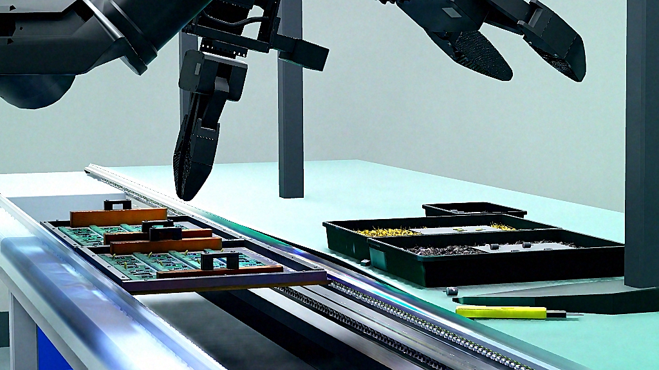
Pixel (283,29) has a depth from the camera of 2.61 m.
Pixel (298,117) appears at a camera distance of 2.63 m.
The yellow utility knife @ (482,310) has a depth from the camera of 1.45 m.
